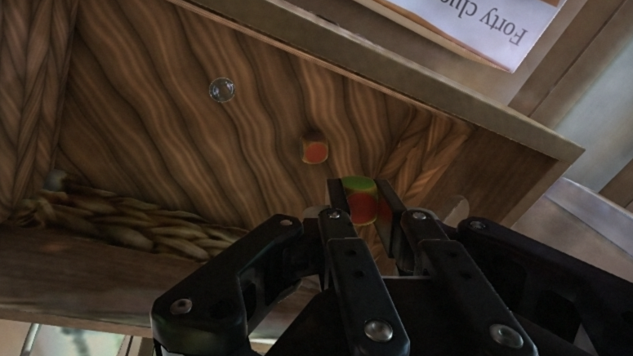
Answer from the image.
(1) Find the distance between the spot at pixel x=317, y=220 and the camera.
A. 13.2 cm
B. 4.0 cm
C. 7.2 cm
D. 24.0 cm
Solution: A. 13.2 cm
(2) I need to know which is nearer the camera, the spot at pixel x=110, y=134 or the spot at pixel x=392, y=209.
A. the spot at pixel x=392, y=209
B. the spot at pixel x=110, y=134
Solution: A. the spot at pixel x=392, y=209
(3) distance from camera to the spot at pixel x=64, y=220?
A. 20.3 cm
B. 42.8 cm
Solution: A. 20.3 cm
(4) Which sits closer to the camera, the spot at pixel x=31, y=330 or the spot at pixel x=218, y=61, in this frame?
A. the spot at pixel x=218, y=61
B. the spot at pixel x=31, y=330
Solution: A. the spot at pixel x=218, y=61
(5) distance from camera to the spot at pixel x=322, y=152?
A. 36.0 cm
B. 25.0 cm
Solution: B. 25.0 cm
